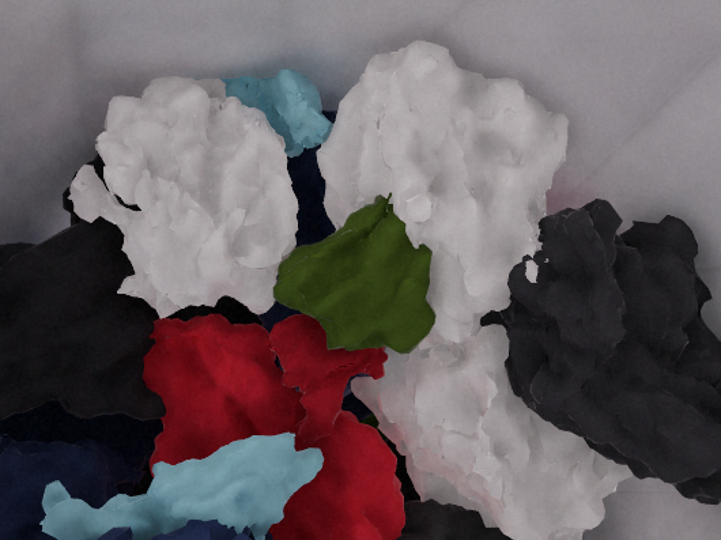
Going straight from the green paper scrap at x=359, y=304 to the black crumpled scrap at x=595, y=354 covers 4.2 cm.
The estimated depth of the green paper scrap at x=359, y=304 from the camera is 15.6 cm.
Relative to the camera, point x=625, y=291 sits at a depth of 15.9 cm.
